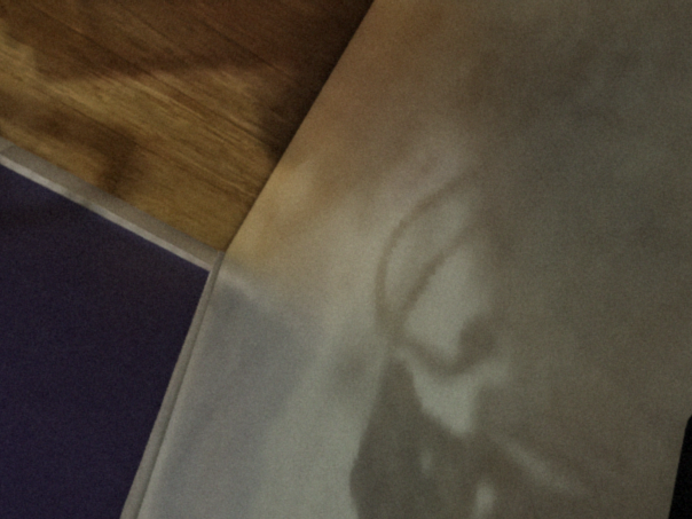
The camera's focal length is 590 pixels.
> How far is pixel column 406, row 277 from the end effector fingertips? Round it.
8 inches
> The gripper needs to line up with pixel column 561, row 52; what side-to-side move does that take? Round it.
Right 4 inches
> How much further along its pointing direction must the tool tip go to reach the level of pixel column 276, row 509? Round it.
7 inches
